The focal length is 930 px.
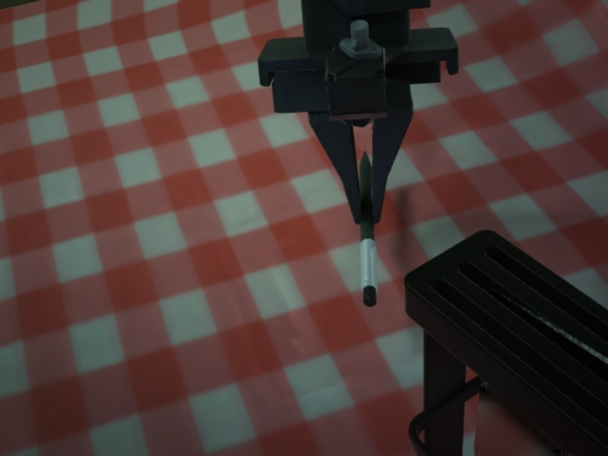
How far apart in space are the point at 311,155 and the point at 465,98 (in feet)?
0.402

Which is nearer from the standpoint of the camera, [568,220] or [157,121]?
[568,220]

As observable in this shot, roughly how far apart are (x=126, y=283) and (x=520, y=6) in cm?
39.9

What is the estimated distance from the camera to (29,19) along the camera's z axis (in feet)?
2.612

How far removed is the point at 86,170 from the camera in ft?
2.065

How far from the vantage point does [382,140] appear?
485 millimetres

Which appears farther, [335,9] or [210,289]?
[210,289]

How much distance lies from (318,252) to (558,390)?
1.141ft

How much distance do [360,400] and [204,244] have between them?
15.2 centimetres

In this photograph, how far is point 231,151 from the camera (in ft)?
2.070

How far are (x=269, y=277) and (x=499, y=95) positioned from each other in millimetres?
231

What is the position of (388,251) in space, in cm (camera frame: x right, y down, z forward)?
(4.9, 1.4, 54.4)

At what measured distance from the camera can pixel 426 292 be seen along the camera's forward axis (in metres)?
0.232

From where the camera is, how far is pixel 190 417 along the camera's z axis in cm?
46.7

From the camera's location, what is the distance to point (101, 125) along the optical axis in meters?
0.668

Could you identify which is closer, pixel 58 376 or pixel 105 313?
pixel 58 376

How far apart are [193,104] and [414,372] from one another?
0.294 metres

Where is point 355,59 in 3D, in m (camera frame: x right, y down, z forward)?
(0.023, -0.073, 0.403)

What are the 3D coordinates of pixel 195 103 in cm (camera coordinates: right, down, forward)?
(-7.9, -9.1, 67.8)

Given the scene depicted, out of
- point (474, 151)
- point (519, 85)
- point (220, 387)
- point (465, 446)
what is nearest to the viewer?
point (465, 446)

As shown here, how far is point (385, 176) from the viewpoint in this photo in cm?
50.1

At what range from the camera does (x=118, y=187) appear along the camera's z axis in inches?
24.11

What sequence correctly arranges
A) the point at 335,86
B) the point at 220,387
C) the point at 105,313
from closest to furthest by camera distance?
the point at 335,86 → the point at 220,387 → the point at 105,313
